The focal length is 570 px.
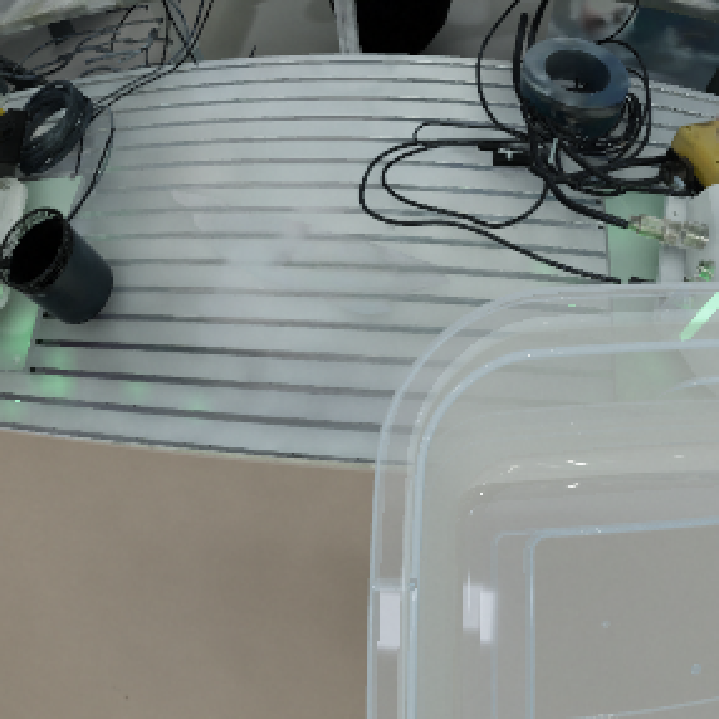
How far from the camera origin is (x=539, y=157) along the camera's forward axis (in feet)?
1.701

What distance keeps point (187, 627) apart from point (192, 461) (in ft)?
0.332

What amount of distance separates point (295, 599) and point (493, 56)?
164.3cm

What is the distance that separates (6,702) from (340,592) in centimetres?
26.4

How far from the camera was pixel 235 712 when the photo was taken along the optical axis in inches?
11.36

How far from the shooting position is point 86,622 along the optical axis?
313mm

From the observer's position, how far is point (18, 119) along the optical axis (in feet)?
1.783

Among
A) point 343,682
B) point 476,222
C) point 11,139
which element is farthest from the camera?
point 11,139

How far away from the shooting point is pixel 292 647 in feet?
0.978

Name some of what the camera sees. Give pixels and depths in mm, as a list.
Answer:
- pen cup (71, 277): 478 mm

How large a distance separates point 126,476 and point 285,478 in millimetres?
106

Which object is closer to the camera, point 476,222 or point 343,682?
point 343,682

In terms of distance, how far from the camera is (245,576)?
31.3cm

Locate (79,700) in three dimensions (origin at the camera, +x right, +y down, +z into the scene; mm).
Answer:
(-189, 216, 297)

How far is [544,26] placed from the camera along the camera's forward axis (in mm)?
1539

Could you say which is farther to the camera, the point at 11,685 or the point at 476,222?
the point at 476,222

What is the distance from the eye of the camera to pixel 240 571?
1.032 ft

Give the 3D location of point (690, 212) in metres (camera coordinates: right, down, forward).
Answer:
(0.305, -0.142, 0.461)
